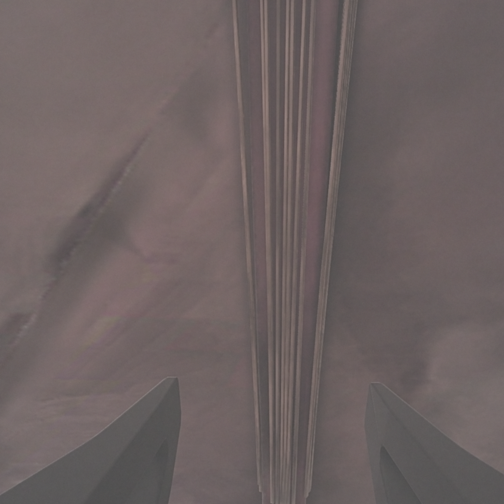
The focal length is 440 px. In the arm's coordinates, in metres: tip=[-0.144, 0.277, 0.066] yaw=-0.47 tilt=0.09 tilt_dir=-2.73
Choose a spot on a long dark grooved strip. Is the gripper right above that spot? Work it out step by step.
Long dark grooved strip: at (286, 447)
Spot straight below the gripper: (281, 263)
Offset right in the image ≈ 0.006 m
Offset up in the image ≈ -0.100 m
Image right, in the arm's axes = (cos(yaw), sin(yaw)) = (cos(-0.47), sin(-0.47)) = (0.892, -0.453)
Image up, in the arm's axes = (-sin(yaw), cos(yaw)) = (0.453, 0.892)
Move = offset right × image right + offset up × image up = 0.006 × (0.892, -0.453) + (-0.100) × (0.453, 0.892) = (-0.040, -0.092) m
Goal = tip + move = (-0.144, 0.277) + (-0.040, -0.092) = (-0.184, 0.185) m
Distance to move = √((-0.040)² + (-0.092)²) = 0.100 m
Lined up (within 0.02 m)? 0.100 ≥ 0.02, so no
